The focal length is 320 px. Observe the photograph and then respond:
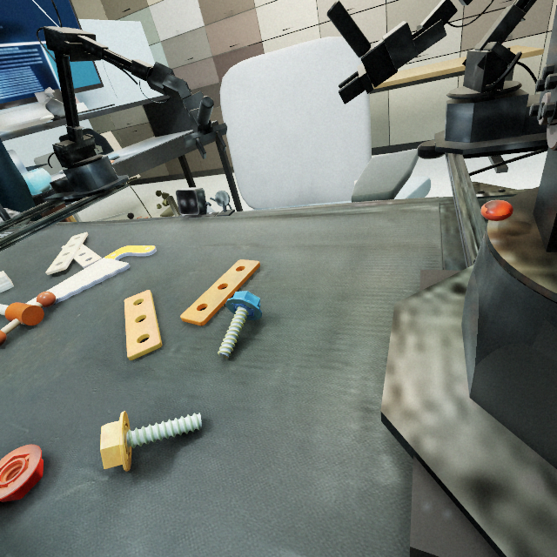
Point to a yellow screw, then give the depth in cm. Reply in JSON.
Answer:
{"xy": [116, 445], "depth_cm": 18.6}

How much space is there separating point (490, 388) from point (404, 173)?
2.026 feet

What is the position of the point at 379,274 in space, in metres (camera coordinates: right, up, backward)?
(0.099, 0.004, -0.316)

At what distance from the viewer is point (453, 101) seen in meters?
0.526

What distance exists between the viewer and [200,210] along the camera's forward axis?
22.26 inches

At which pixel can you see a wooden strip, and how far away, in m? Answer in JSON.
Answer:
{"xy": [67, 250], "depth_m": 0.547}

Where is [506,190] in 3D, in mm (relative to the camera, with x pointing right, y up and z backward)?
(289, 112, -404)

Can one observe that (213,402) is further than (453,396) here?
Yes

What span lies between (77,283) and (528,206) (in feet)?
1.593

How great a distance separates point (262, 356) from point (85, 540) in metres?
0.147

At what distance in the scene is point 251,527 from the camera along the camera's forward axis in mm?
161

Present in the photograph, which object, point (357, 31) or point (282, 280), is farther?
point (357, 31)

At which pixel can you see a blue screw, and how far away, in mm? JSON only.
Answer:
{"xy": [245, 303], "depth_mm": 275}

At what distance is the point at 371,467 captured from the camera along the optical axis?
17.2cm

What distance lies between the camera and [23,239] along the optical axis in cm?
70.2

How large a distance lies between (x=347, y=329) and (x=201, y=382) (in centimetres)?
12.4

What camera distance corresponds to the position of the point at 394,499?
0.157 m

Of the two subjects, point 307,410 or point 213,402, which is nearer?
point 307,410

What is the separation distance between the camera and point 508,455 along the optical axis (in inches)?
5.10

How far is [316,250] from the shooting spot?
38.4cm
